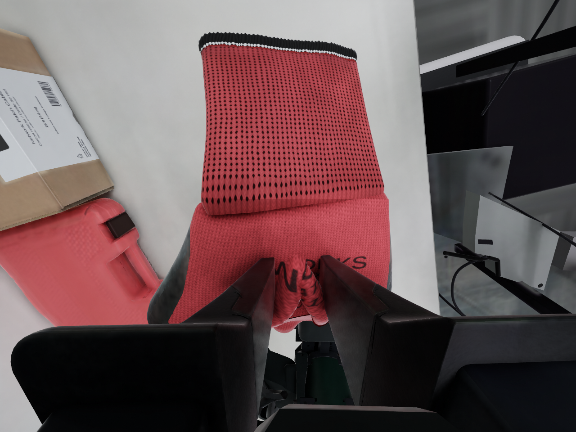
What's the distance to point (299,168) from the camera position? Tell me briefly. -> Approximately 9.9 cm.
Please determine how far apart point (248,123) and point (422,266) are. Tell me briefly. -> Approximately 53.5 cm.
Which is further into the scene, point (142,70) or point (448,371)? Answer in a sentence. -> Point (142,70) is the farther one.
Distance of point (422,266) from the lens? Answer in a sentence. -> The camera is 51.2 cm from point (422,266).
